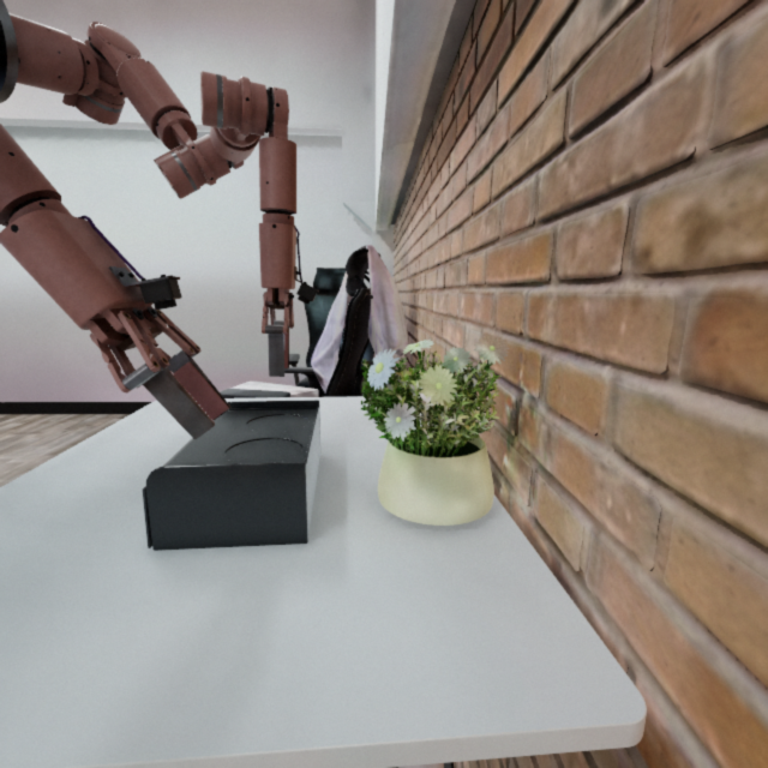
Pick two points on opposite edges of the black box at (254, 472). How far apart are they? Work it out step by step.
True size ≈ 17.1 cm
Endpoints: (147, 478), (317, 470)
Apparent size = √((317 − 147)² + (478 − 470)²) = 170 px
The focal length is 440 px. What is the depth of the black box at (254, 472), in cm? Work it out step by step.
Distance = focal length × true size ÷ apparent size = 440 × 17.1 ÷ 170 = 44.3 cm
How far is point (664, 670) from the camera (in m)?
0.253
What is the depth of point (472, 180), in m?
0.753
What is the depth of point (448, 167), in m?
0.979
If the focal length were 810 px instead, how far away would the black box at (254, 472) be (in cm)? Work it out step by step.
Distance = focal length × true size ÷ apparent size = 810 × 17.1 ÷ 170 = 81.5 cm
